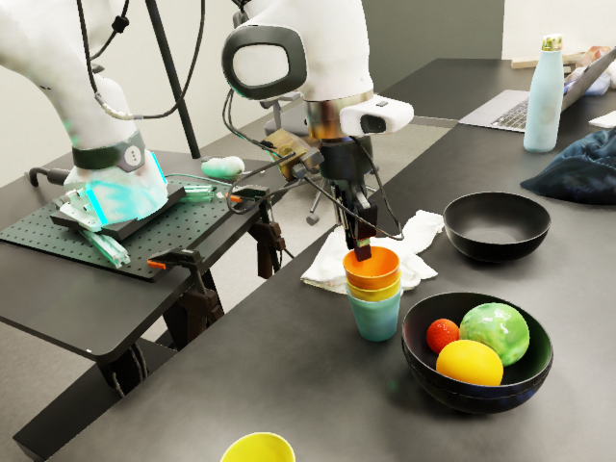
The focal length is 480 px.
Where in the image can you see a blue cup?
(378, 321)

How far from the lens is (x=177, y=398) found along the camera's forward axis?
66.7 cm

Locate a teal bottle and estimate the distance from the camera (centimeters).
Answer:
(537, 119), 107.8 centimeters

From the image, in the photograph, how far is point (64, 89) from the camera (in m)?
0.733

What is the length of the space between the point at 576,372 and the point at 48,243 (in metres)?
0.910

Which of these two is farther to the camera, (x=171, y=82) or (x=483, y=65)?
(x=483, y=65)

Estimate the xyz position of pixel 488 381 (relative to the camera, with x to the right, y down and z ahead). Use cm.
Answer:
(19.8, 16.6, 52.5)

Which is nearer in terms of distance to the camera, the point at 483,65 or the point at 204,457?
the point at 204,457

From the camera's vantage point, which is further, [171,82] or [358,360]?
[171,82]

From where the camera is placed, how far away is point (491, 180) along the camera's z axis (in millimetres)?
1045

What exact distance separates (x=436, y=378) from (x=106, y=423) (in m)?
0.445

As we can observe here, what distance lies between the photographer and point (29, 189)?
1.196 m

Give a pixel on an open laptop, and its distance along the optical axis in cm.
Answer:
(511, 112), 133.4 cm

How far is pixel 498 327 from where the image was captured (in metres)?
0.567

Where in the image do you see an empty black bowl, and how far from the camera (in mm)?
[487,233], 873 mm

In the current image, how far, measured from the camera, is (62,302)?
2.522 ft

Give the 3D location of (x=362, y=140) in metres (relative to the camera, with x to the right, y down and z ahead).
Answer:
(0.068, -0.114, 0.595)

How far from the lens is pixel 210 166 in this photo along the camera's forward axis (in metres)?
1.055

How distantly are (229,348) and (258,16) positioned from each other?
1.544ft

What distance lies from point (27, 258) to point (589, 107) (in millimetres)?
1409

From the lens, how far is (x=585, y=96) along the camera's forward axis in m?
1.359

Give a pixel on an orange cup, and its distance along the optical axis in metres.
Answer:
(387, 271), 0.692 metres
